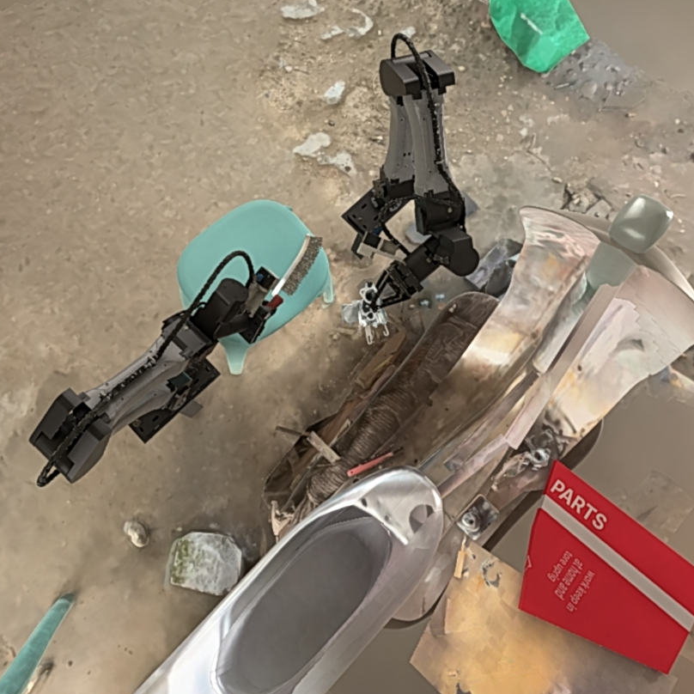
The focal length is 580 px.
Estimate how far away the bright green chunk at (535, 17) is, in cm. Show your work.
True size: about 24.0 cm
Opposite edges: (500, 37), (568, 0)
Size in pixels = sqrt((568 - 500)^2 + (37 - 0)^2) = 77 px
Distance from the camera = focal length * true size / size in pixels = 580 * 24.0 / 77 = 180.8 cm
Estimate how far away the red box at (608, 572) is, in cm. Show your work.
True size: about 24.4 cm
Opposite edges: (577, 635), (634, 520)
Size in pixels = sqrt((634 - 577)^2 + (635 - 520)^2) = 128 px
Distance from the camera = focal length * true size / size in pixels = 580 * 24.4 / 128 = 110.6 cm
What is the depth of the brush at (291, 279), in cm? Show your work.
True size: about 17.8 cm
Opposite edges: (276, 307), (317, 236)
Size in pixels = sqrt((317 - 276)^2 + (307 - 236)^2) = 82 px
Distance from the camera = focal length * true size / size in pixels = 580 * 17.8 / 82 = 125.9 cm
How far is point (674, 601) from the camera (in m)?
1.111
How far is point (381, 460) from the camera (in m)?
1.212
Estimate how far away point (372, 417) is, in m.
1.278
